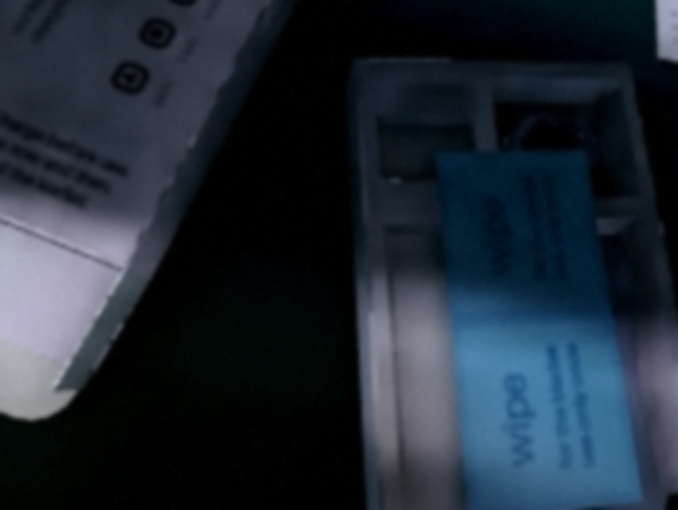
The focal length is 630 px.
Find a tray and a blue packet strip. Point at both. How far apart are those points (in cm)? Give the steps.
Tray: at (398, 439), depth ≈ 17.4 cm
Blue packet strip: at (536, 437), depth ≈ 17.8 cm
Gap in the image plane ≈ 3.9 cm
Depth gap = 17.8 - 17.4 = 0.4 cm
Total distance = √(gap in the image plane² + depth gap²) = √(3.9² + 0.4²) = 3.9 cm
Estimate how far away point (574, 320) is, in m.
0.19
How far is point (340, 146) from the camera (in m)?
0.22
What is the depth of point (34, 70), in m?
0.18
